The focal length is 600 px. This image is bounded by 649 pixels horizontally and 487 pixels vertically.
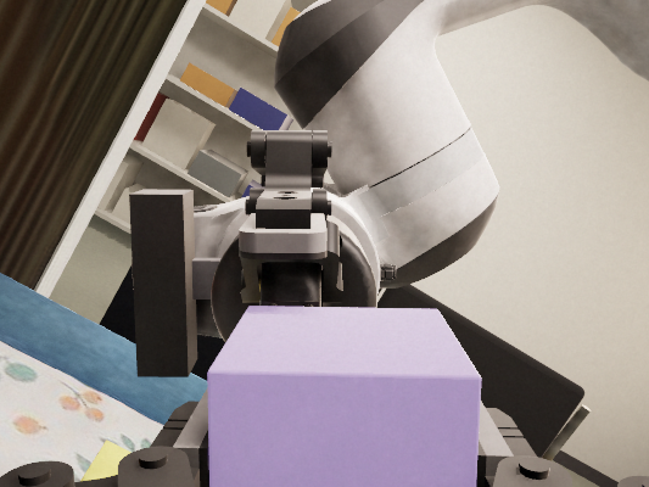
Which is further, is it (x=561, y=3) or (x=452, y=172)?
(x=561, y=3)

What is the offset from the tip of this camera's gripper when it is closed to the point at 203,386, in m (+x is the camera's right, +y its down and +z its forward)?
(-0.151, 0.129, 0.588)

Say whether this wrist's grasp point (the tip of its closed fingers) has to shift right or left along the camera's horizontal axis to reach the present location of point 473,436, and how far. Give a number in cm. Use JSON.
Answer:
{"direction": "right", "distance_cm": 2.3}

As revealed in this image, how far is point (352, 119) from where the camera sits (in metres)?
0.355

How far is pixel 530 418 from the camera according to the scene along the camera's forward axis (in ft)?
4.064

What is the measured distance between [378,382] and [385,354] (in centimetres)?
1.1

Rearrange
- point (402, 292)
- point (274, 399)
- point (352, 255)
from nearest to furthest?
point (274, 399) < point (352, 255) < point (402, 292)

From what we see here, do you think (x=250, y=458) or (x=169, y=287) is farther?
(x=169, y=287)

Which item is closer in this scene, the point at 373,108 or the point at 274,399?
the point at 274,399

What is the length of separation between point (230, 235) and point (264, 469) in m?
0.206

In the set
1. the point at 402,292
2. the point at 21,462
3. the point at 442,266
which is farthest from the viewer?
the point at 402,292

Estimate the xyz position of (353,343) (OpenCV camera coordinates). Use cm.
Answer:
(0.6, 2.1, 12.8)

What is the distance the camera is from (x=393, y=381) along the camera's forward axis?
0.362 feet

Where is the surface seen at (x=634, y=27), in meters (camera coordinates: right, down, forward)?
(0.196, -0.136, 0.383)

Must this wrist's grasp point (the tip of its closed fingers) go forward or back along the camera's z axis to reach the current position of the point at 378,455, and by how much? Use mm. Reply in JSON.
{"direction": "back", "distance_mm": 34}

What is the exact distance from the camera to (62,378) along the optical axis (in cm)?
58.5

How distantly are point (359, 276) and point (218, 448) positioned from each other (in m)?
0.158

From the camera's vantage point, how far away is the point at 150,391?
0.657 meters

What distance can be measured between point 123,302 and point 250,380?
1.989 meters

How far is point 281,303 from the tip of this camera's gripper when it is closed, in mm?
71

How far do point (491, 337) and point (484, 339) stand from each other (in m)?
0.015

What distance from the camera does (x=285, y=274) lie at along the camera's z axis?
21.5 centimetres

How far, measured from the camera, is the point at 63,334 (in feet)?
2.189

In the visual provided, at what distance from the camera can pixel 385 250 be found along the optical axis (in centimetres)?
37.5

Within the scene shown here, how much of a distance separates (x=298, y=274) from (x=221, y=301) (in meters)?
0.064

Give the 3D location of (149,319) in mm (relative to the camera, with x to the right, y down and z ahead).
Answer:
(-85, 37, 291)

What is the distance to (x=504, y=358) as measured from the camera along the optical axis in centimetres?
123.2
